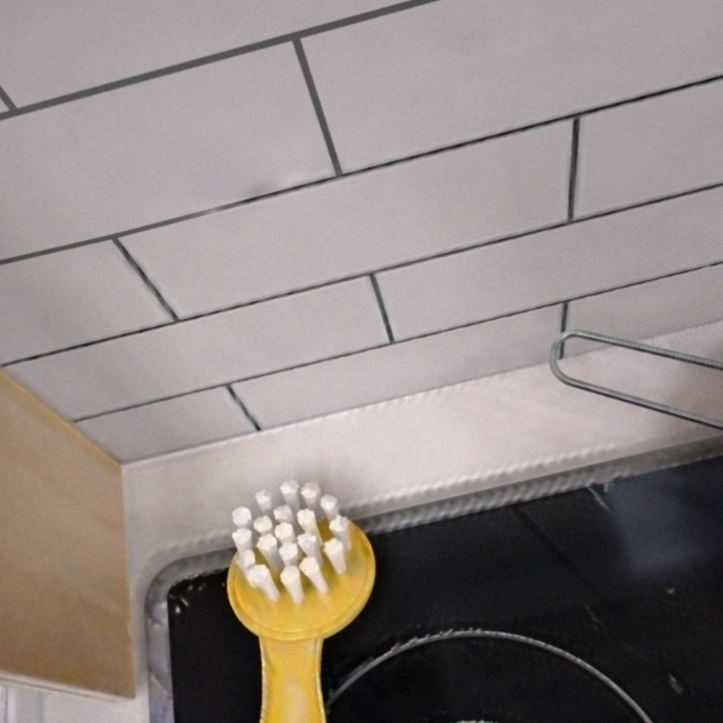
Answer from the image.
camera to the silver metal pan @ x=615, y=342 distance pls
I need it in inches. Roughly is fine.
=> about 9 in
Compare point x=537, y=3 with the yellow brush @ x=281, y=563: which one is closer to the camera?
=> point x=537, y=3
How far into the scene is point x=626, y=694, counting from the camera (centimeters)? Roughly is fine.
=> about 22 cm
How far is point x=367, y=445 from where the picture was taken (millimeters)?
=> about 270 mm
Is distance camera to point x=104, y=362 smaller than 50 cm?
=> yes
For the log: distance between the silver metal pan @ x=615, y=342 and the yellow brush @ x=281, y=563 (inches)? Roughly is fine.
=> about 4 in
